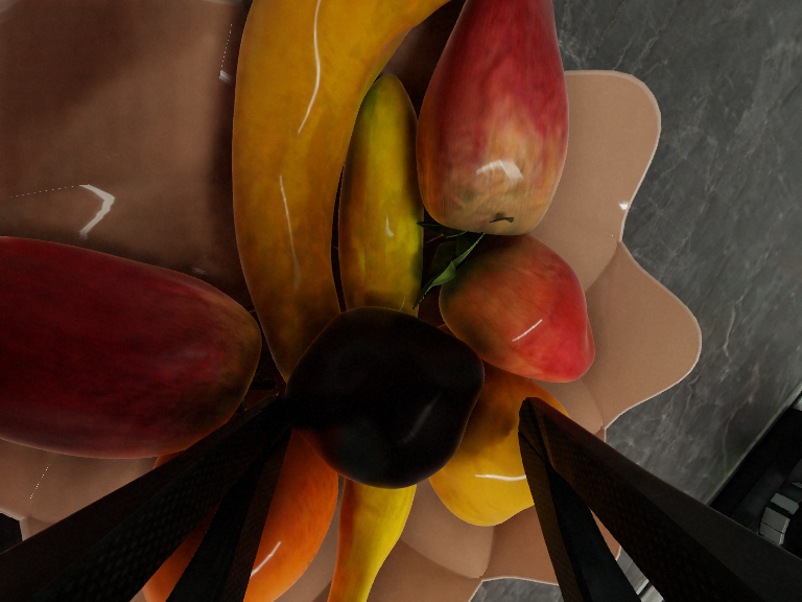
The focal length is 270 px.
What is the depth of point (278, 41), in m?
0.061
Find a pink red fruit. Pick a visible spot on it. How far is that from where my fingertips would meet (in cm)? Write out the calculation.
Where the fingertips would meet: pixel (405, 421), depth ≈ 8.6 cm
Pink red fruit: pixel (506, 125), depth ≈ 7.2 cm
Forward = object depth − fingertip depth = 7.2 − 8.6 = -1.4 cm
Right of the fingertips ≈ 2.7 cm
Down from the fingertips ≈ -8.5 cm
Total distance = √(forward² + right² + down²) = √((-1.4)² + 2.7² + (-8.5)²) = 9.0 cm
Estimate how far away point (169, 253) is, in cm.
10.0
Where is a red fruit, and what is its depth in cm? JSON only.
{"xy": [516, 333], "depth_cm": 8.8}
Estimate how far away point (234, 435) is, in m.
0.061
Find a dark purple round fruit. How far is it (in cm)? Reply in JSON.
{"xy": [374, 426], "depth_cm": 7.0}
